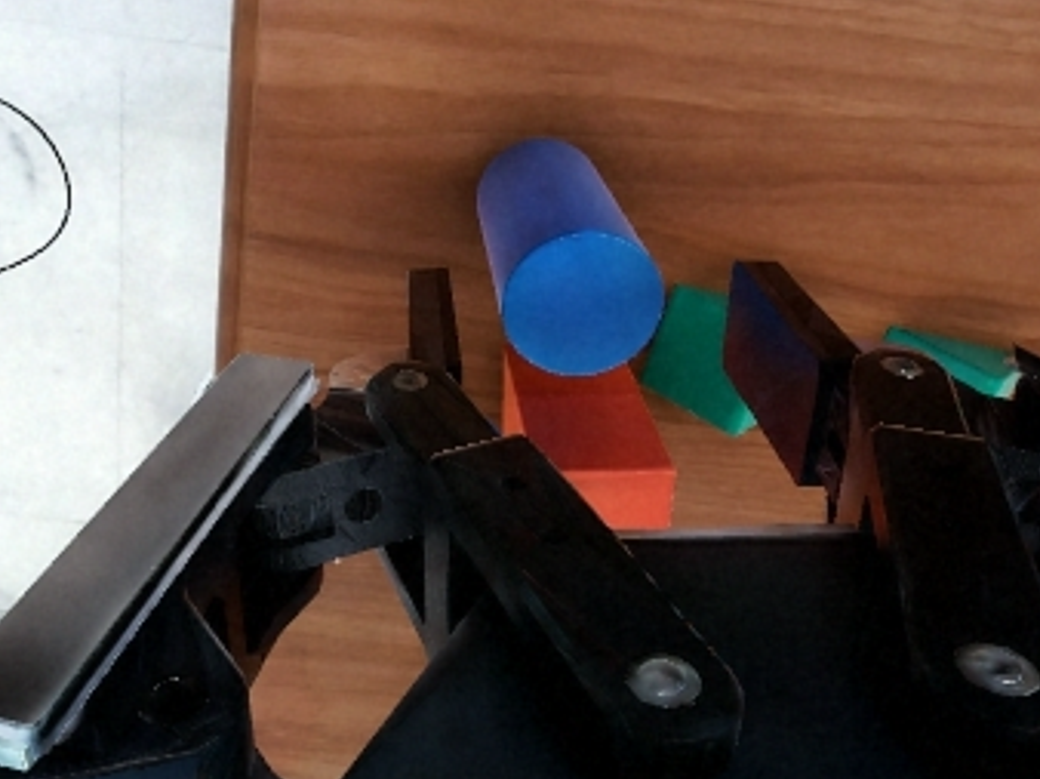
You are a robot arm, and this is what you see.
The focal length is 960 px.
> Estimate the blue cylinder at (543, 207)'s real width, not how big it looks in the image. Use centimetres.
2.8
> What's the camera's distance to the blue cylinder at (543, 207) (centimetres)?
18.5
